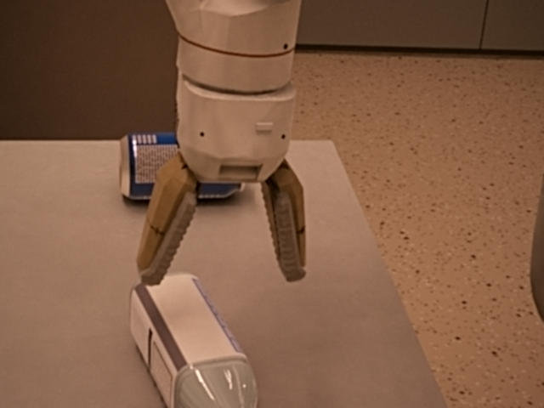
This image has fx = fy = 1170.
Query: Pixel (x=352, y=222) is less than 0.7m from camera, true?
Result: no
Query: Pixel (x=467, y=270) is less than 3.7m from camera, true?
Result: yes
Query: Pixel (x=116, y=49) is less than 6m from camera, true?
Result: yes
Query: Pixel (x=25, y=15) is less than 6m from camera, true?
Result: yes
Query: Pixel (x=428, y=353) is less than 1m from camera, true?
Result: no
